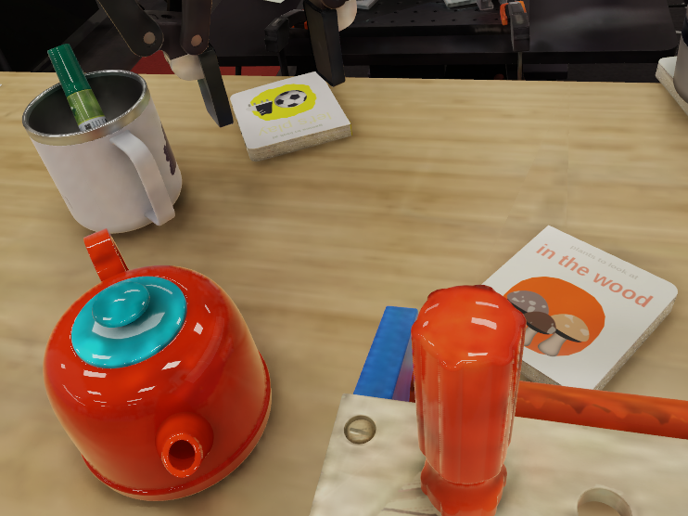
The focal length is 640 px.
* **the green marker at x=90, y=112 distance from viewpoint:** 18 in
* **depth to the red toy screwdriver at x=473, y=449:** 6 in
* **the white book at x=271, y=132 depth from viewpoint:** 21 in
